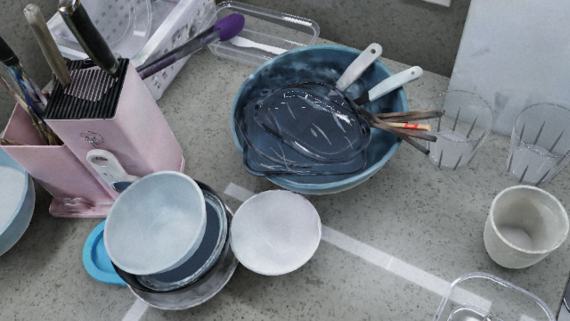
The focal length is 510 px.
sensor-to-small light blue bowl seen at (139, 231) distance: 73.6 centimetres
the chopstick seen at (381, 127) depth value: 70.8 centimetres
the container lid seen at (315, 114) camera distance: 75.0 centimetres
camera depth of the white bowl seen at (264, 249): 74.0 centimetres
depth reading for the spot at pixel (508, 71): 72.1 centimetres
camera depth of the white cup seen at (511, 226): 71.6 centimetres
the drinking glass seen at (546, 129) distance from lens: 74.5 centimetres
